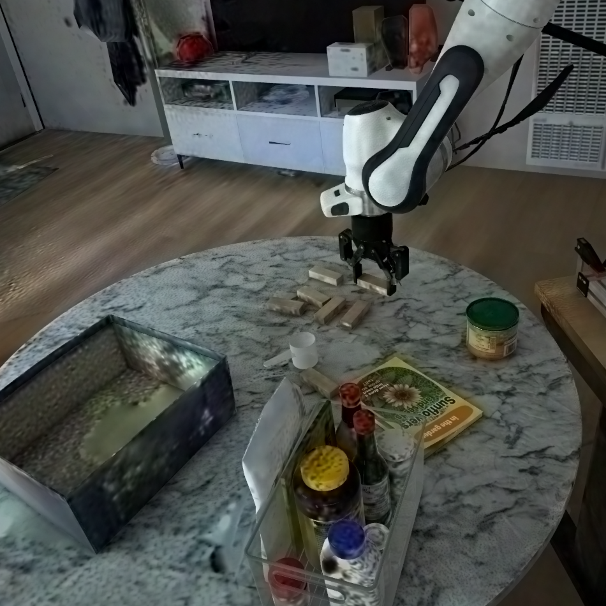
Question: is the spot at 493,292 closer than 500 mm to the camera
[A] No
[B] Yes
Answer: A

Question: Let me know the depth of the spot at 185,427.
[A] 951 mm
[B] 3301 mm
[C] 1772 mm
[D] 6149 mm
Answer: A

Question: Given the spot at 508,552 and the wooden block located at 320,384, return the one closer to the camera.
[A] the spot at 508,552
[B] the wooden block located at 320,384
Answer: A

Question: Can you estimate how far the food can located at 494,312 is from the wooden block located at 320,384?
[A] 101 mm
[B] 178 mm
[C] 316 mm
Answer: C

